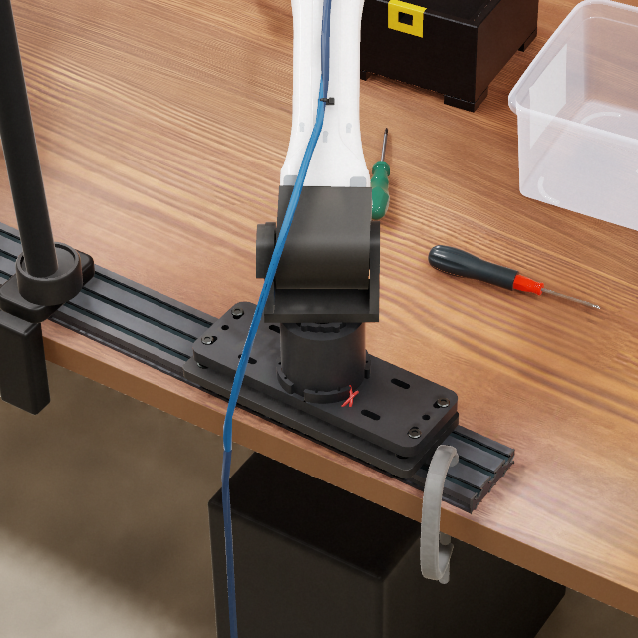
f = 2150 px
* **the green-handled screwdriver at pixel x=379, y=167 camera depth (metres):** 1.83
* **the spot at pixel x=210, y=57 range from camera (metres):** 1.98
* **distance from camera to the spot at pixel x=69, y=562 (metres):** 2.51
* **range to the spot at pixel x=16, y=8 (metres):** 2.05
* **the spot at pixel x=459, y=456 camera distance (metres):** 1.56
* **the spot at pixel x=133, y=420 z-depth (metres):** 2.69
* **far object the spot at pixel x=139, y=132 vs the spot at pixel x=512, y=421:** spot at pixel x=139, y=132
